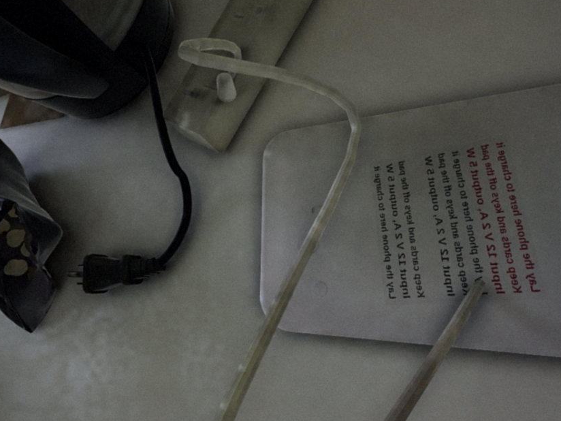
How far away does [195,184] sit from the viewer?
191 millimetres

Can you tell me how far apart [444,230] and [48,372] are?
270 mm

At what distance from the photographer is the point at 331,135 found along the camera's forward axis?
0.522 feet

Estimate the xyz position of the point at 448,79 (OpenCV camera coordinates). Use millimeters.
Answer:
(89, -70, 163)

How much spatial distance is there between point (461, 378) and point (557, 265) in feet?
0.193

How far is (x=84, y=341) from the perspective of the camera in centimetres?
18.3

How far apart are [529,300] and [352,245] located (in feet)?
0.223

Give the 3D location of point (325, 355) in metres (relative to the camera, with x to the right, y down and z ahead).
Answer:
(0.022, 0.073, 0.142)

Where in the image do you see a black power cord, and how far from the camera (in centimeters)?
(131, 274), 17.0 centimeters

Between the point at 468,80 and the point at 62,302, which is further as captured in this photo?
the point at 62,302

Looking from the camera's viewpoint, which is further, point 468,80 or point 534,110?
point 468,80

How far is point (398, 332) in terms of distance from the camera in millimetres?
126

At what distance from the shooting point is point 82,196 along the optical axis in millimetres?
221

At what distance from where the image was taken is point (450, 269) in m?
0.127

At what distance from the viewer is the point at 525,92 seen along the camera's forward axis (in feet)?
0.456

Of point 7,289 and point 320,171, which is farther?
point 7,289

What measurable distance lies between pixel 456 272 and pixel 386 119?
8.1 centimetres

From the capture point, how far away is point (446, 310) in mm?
124
